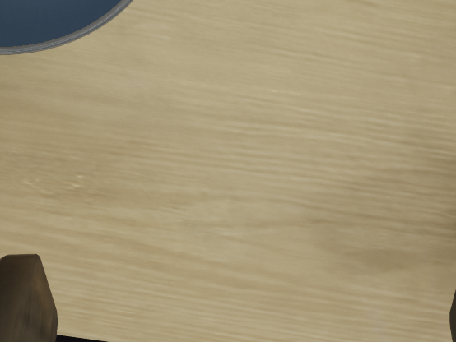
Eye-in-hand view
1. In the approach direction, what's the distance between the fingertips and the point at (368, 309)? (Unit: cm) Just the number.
15.7
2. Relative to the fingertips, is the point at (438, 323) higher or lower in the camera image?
lower
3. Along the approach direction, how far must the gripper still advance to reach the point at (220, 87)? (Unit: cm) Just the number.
16.1
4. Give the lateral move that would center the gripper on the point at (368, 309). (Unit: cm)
right 5.9
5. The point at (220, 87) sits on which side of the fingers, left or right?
left
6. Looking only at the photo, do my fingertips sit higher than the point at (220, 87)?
no
